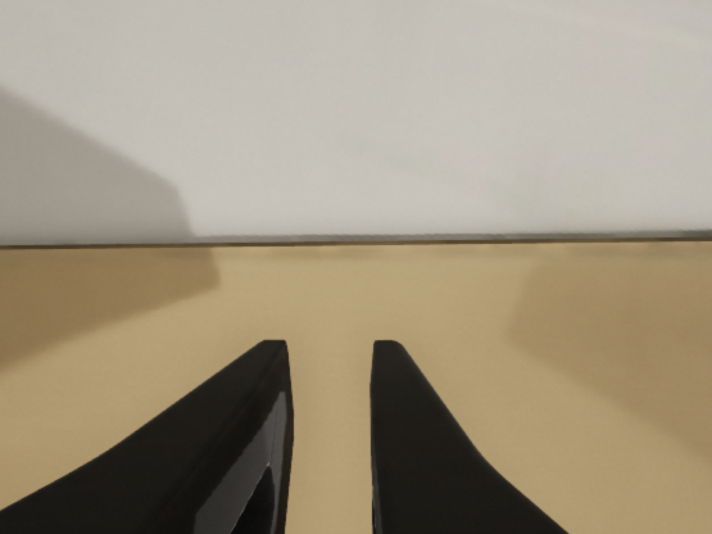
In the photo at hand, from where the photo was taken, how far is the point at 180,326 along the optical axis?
111 millimetres

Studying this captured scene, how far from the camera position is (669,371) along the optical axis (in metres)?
0.109

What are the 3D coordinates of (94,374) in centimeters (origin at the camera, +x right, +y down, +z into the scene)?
(-4.4, 1.8, 11.4)

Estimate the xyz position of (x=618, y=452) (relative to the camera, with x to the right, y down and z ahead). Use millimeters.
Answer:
(46, 32, 113)

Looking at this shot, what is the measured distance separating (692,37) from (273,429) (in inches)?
3.27

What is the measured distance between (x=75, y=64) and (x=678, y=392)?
0.110 metres

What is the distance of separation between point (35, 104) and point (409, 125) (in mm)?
58

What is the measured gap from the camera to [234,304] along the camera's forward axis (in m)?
0.109

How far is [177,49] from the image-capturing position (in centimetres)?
10.2

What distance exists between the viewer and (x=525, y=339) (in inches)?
4.26

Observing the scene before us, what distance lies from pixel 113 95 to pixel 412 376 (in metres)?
0.070

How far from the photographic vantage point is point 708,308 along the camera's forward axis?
105 millimetres

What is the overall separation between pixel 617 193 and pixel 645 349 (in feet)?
0.087

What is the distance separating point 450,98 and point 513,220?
2.2cm

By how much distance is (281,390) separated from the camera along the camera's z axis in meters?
0.075

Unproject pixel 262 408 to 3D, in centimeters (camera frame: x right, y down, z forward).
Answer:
(-0.9, 1.3, 6.3)

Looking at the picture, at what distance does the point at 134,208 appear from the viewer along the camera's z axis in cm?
10.9

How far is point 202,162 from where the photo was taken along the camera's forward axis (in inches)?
4.18
